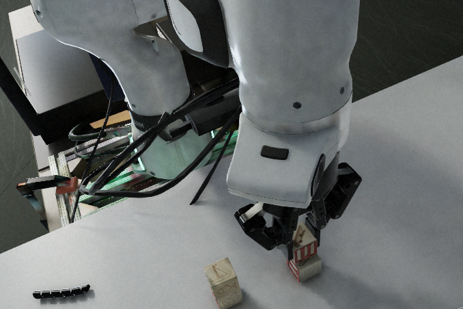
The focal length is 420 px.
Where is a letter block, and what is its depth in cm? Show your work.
Position in the image: (304, 237)
Endpoints: (304, 225), (304, 259)
Size in pixels = 259 − 225 = 34 px
Real size ≈ 4.0 cm
Distance from the camera = focal length × real size ÷ size in pixels = 420 × 4.0 ÷ 34 = 49.4 cm
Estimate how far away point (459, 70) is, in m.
0.730
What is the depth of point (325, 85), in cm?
29.4
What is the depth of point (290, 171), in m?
0.307
